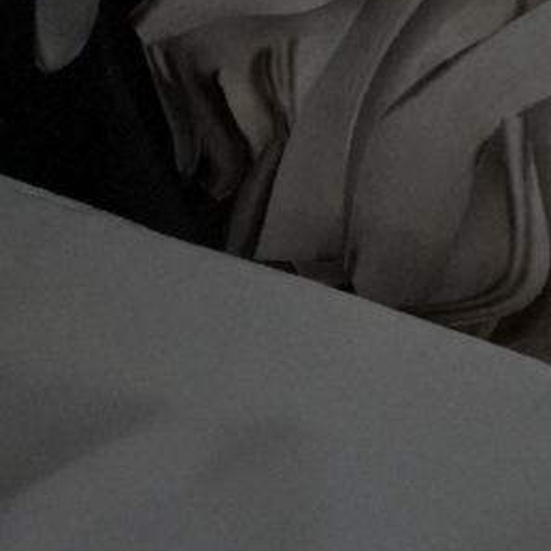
Prompt: Quick one: depth of the spot at pixel 384,360?
Response: 34.3 inches

Prompt: Which is closest to the camera between the spot at pixel 47,99 and the spot at pixel 371,499?
Response: the spot at pixel 371,499

Prompt: If I'm looking through this camera, how far away is the spot at pixel 153,322?
Response: 35.0 inches

Prompt: Depth reading at the spot at pixel 529,298?
Response: 36.0 inches

Prompt: If you measured straight from the spot at pixel 529,298 to the spot at pixel 153,322 with a ruler, what would you get?
Response: 4.3 inches

